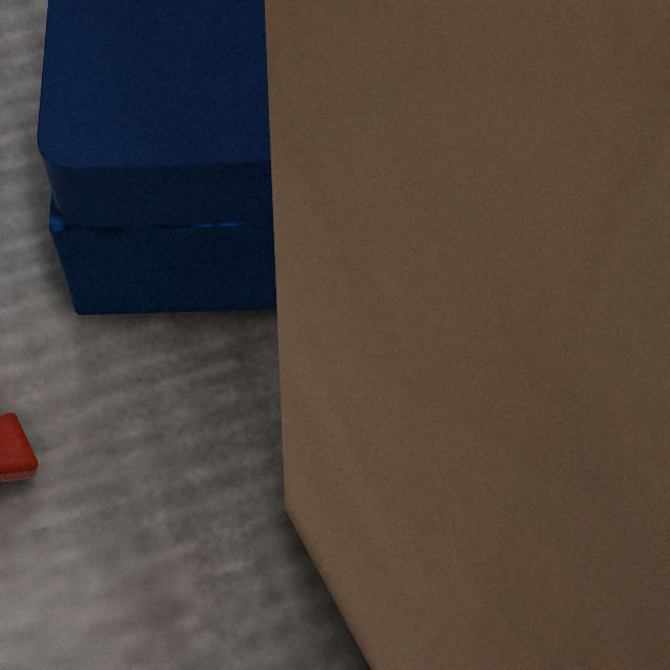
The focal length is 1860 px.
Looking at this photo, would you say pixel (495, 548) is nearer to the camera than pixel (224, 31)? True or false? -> True.
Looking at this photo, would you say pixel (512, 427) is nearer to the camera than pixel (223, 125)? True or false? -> True.
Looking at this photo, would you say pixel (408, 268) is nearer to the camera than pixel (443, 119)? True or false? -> False.
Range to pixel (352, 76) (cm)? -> 24.2
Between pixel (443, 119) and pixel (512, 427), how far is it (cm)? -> 4.5
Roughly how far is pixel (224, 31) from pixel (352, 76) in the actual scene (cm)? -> 16.9
